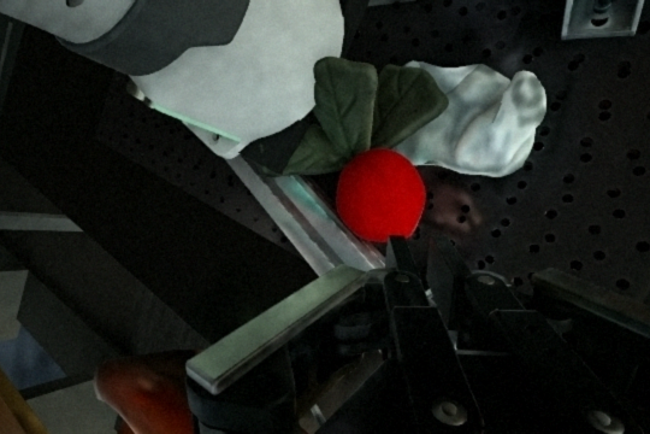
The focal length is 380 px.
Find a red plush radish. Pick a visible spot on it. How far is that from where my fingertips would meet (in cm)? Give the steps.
Where the fingertips would meet: pixel (415, 257), depth ≈ 16.7 cm
Red plush radish: pixel (343, 98), depth ≈ 27.0 cm
Ahead = object depth − fingertip depth = 27.0 − 16.7 = 10.3 cm
Right of the fingertips ≈ -2.4 cm
Down from the fingertips ≈ -10.1 cm
Distance = √(ahead² + right² + down²) = √(10.3² + (-2.4)² + (-10.1)²) = 14.6 cm
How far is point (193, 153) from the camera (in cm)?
43.6
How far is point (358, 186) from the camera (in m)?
0.27
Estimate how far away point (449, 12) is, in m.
0.30
